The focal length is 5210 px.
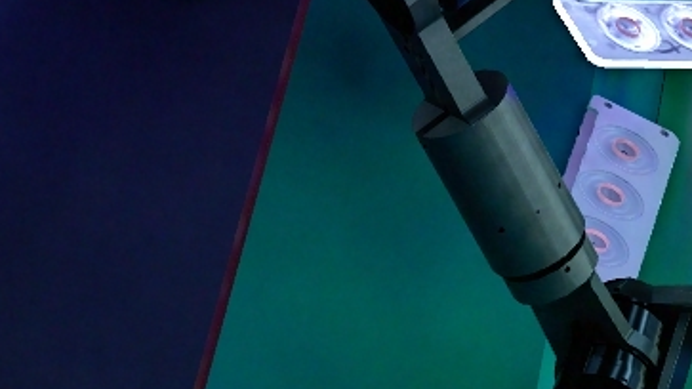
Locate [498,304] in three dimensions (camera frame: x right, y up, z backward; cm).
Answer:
(10.7, -7.7, -366.8)

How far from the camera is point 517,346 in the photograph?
143.31 inches

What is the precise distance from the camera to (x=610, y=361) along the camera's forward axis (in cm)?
326.3

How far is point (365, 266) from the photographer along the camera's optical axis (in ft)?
11.935

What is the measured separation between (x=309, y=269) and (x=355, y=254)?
4.8cm

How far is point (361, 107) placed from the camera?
3.777 metres

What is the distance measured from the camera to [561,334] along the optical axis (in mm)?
3282

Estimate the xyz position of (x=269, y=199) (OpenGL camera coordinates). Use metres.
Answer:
(-0.053, -0.003, -3.650)

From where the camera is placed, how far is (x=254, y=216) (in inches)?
142.85

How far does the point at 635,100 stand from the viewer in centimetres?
392.6

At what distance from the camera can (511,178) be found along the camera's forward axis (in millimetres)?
3190

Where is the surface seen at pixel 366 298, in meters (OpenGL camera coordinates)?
(0.015, -0.072, -3.611)

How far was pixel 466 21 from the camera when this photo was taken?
3.166 m
